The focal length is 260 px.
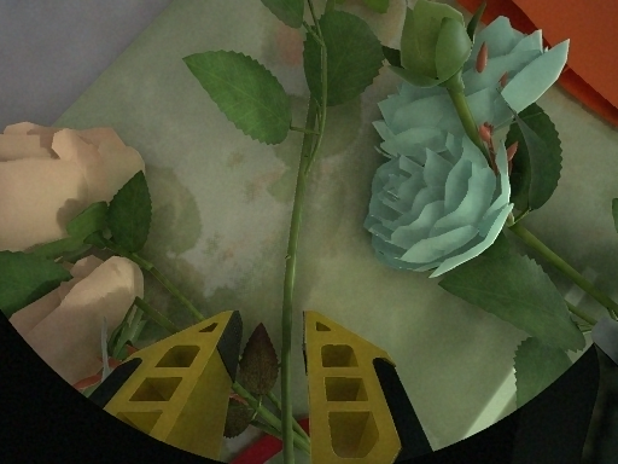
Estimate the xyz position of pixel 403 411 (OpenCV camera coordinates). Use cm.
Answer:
(2.3, 4.3, 6.3)

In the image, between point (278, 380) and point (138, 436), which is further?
point (278, 380)

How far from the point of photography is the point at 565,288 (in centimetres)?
14.4

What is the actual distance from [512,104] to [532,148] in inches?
0.71

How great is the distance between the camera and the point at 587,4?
0.148 m

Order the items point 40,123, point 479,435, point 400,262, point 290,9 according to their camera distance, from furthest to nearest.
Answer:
point 40,123 → point 400,262 → point 290,9 → point 479,435

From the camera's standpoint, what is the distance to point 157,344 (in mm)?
86

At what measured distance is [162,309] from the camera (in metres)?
0.146

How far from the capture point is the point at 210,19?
16.6 centimetres

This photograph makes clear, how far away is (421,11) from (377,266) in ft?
0.358

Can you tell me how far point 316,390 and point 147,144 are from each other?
0.162 meters

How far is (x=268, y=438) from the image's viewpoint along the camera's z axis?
0.134 metres

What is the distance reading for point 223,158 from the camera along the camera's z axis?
15.5 cm

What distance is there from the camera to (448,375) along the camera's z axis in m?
0.139

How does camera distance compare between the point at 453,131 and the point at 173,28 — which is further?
the point at 173,28

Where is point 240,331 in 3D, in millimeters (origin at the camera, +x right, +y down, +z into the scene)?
(-29, 42, 111)

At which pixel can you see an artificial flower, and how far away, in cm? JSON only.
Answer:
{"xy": [334, 76], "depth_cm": 12.7}

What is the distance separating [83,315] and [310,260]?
0.099 meters
